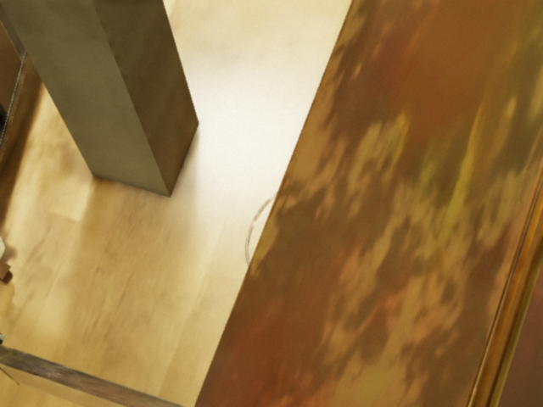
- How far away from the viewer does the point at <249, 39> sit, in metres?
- 2.23 meters.
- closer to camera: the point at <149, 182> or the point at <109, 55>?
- The point at <109, 55>.
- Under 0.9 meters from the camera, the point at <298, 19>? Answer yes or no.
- No.
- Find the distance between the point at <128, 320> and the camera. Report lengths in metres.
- 2.07 meters.
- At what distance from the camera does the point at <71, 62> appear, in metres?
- 1.72 meters.
